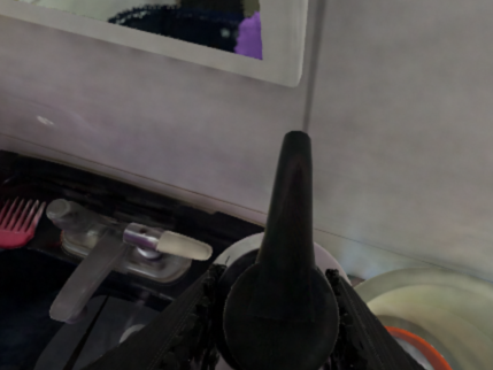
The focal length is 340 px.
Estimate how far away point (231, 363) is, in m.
0.074
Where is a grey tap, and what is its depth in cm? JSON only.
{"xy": [107, 254], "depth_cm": 34.3}
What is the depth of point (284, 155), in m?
0.072
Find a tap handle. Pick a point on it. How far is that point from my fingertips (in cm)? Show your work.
Where the fingertips would meet: pixel (276, 286), depth ≈ 9.6 cm
Tap handle: pixel (137, 234), depth ≈ 31.0 cm
Forward = object depth - fingertip depth = 31.0 - 9.6 = 21.4 cm
Right of the fingertips ≈ -13.2 cm
Down from the fingertips ≈ 3.0 cm
Distance = √(forward² + right² + down²) = √(21.4² + (-13.2)² + 3.0²) = 25.3 cm
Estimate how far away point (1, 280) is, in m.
0.413
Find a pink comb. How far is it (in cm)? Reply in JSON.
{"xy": [1, 234], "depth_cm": 38.6}
